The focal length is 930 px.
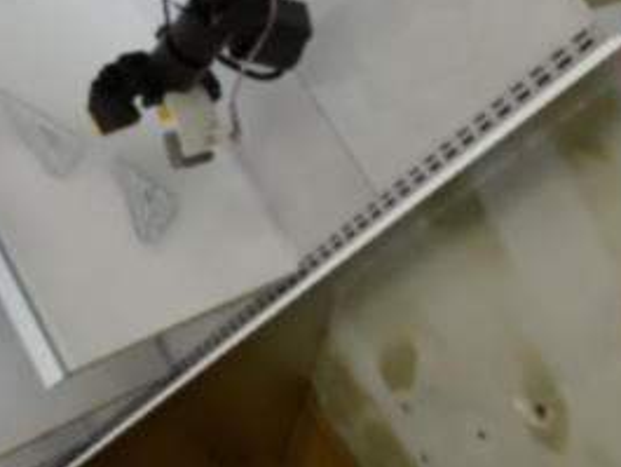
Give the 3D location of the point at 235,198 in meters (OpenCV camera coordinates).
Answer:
(-0.091, -0.043, 1.122)

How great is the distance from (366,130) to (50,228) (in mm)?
354

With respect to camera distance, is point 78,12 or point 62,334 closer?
point 62,334

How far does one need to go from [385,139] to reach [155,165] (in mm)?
273

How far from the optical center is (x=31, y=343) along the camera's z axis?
0.903 meters

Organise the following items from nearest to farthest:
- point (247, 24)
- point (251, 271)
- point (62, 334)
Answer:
point (247, 24) → point (62, 334) → point (251, 271)

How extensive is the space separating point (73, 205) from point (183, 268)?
142 mm

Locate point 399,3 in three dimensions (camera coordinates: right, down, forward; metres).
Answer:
(0.087, -0.228, 0.932)

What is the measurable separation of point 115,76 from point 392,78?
0.284 metres

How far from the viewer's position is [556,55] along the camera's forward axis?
847mm

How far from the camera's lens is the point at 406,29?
3.071ft

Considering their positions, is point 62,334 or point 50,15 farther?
point 50,15

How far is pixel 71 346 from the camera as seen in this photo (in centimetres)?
90.8

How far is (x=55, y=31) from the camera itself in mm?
1089

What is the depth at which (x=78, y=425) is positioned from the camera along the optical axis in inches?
63.73

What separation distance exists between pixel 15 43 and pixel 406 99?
459 millimetres

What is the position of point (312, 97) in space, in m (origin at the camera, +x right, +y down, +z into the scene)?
(0.002, -0.153, 1.045)

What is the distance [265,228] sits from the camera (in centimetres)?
112.6

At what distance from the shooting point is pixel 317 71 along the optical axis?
3.377ft

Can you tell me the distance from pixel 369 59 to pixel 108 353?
40.5cm

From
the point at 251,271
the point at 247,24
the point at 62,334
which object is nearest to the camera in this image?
the point at 247,24

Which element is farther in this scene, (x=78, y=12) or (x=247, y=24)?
(x=78, y=12)

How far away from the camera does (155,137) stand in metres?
1.098
